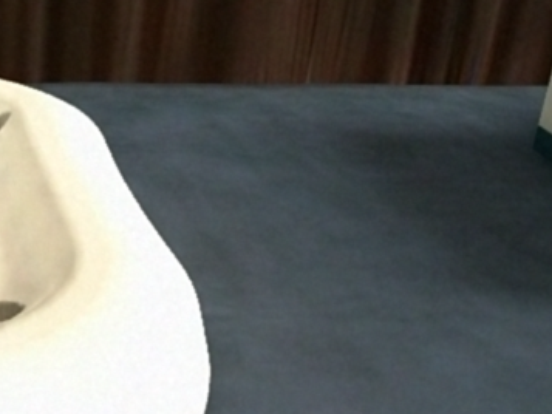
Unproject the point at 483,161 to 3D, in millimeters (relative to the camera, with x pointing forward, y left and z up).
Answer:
(280, -61, 14)

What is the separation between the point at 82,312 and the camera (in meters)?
0.133

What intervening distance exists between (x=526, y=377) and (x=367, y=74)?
283 mm

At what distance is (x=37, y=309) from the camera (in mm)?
132

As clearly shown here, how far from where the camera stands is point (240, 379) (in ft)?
0.534

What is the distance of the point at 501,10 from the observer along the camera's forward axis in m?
0.457

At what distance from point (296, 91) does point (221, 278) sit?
5.49 inches

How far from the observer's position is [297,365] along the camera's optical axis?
170mm

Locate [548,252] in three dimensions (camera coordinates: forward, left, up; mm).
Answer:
(229, -64, -10)

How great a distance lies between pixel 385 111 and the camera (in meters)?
0.311

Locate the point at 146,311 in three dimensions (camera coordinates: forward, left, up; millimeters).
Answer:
(141, 21, -17)

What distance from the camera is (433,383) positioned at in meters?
0.172

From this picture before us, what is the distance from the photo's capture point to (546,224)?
0.244 meters

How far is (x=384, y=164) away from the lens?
0.876 feet

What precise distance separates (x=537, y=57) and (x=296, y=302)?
329 mm
